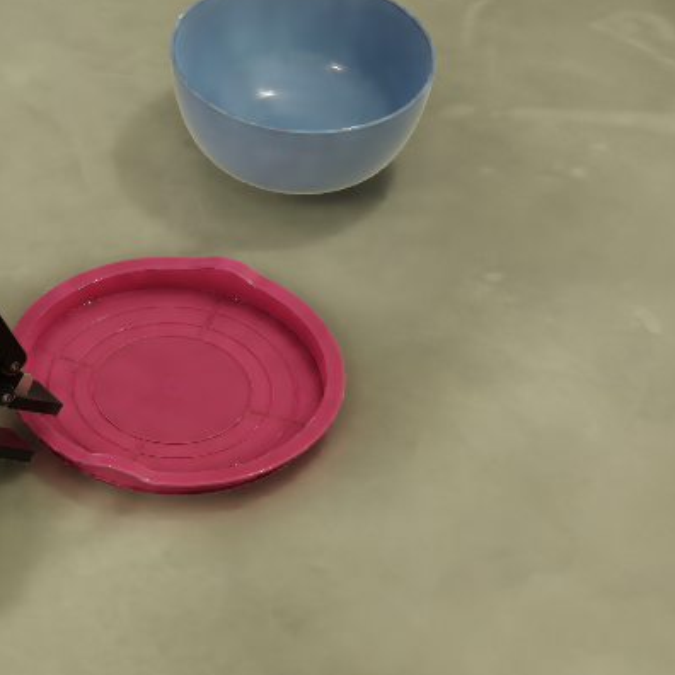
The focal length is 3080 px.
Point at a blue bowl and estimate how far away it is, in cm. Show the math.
Position in the image: (305, 96)
Edges: (173, 84), (432, 84)
Apparent size = 432 - 173 = 259 px
Real size ≈ 14.2 cm
Depth = focal length × real size / apparent size = 3080 × 14.2 / 259 = 168.9 cm
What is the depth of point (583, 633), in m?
1.490
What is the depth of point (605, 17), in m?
1.875
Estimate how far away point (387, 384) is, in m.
1.620
